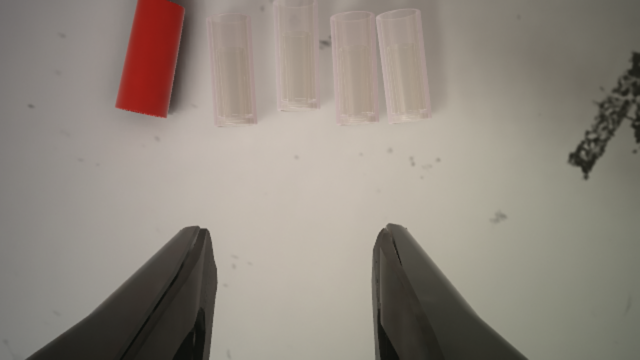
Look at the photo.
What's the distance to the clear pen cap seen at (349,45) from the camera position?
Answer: 20.2 centimetres
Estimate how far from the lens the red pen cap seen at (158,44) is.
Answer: 20.1 centimetres
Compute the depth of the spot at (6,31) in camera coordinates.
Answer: 21.7 centimetres
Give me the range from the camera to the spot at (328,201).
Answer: 21.9 centimetres
